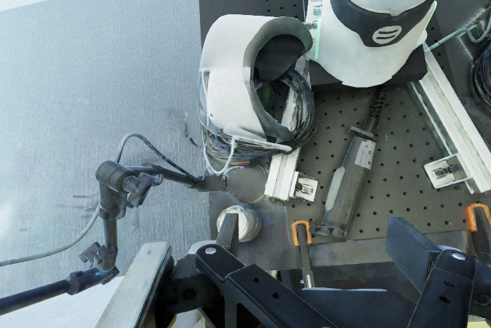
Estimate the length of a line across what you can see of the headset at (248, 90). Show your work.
Physical span ≈ 17.3 cm
Edges: (239, 140), (263, 16)
Span in the image = √((263 - 239)² + (140 - 16)²) = 126 px
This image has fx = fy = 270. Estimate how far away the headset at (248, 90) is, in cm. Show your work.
Distance from the camera = focal length × physical span / span in the image = 270 × 17.3 / 126 = 37.1 cm
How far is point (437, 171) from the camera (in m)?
0.42
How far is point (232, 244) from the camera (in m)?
0.12
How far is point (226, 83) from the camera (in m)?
0.34
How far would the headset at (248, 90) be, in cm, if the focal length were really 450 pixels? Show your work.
Distance from the camera = focal length × physical span / span in the image = 450 × 17.3 / 126 = 61.8 cm
